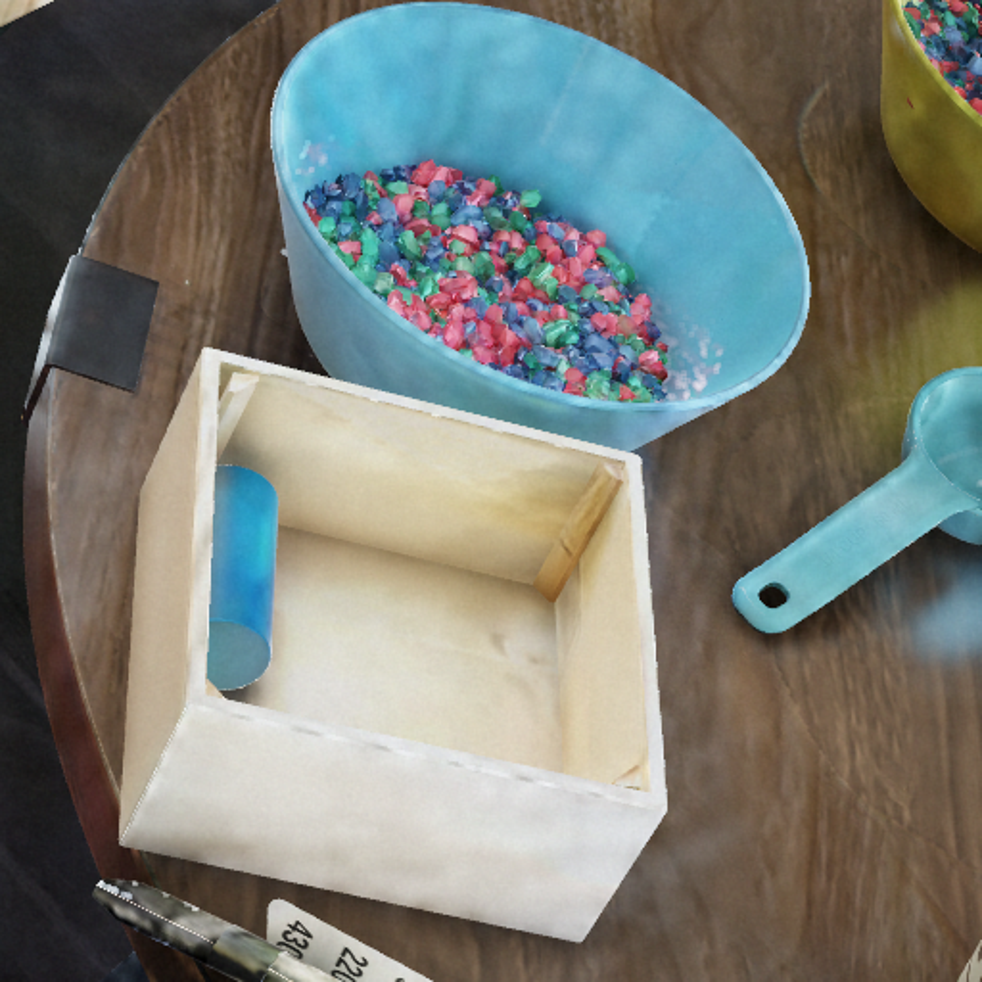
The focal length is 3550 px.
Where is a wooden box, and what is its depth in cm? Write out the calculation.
Location: (461, 608)
Endpoints: (134, 590), (659, 701)
Size in pixels = √((659 - 134)² + (701 - 590)²) = 537 px
Physical size ≈ 14.7 cm
Depth = focal length · physical size / size in pixels = 3550 · 14.7 / 537 = 97.2 cm
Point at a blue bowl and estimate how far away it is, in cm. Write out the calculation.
Location: (499, 100)
Endpoints: (274, 158), (809, 290)
Size in pixels = √((809 - 274)² + (290 - 158)²) = 551 px
Physical size ≈ 17.1 cm
Depth = focal length · physical size / size in pixels = 3550 · 17.1 / 551 = 110.2 cm
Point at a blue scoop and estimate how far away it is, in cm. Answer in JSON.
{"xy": [944, 482], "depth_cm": 112.0}
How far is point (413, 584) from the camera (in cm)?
103.6
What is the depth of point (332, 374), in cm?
107.8
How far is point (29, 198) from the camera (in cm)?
267.0
